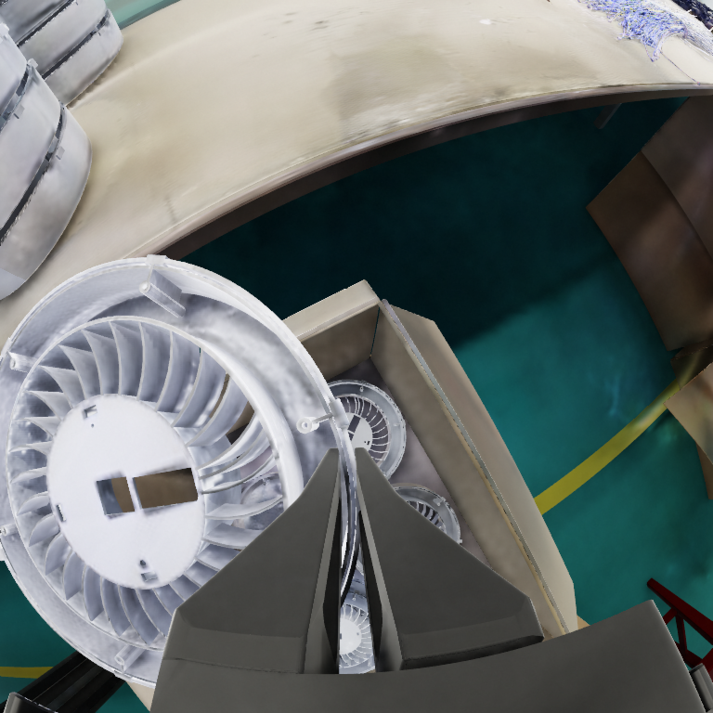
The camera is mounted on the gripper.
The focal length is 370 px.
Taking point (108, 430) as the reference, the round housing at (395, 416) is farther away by 42.5 cm.
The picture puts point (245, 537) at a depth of 10.4 cm.
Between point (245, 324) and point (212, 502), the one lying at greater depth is point (245, 324).
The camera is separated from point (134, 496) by 9.6 cm.
